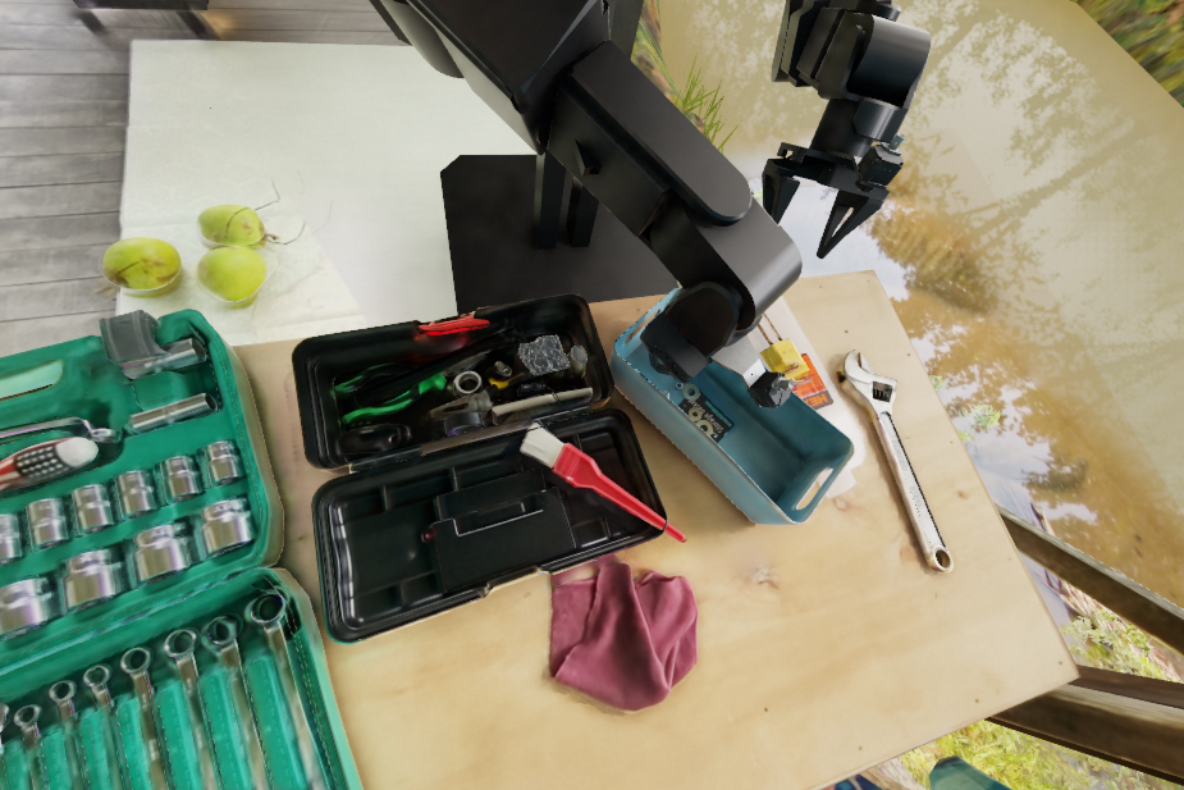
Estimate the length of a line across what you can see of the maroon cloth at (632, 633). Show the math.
Physical size ≈ 15.4 cm
Edges: (550, 631), (696, 636)
Apparent size = √((696 - 550)² + (636 - 631)²) = 146 px
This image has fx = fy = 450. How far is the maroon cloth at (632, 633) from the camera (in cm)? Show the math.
Depth = focal length · physical size / apparent size = 450 · 15.4 / 146 = 47.5 cm
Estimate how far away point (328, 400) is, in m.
0.473
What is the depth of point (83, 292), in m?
1.234
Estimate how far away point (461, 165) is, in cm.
126.8
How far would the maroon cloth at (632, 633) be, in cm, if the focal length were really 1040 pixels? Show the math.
Depth = focal length · physical size / apparent size = 1040 · 15.4 / 146 = 109.7 cm
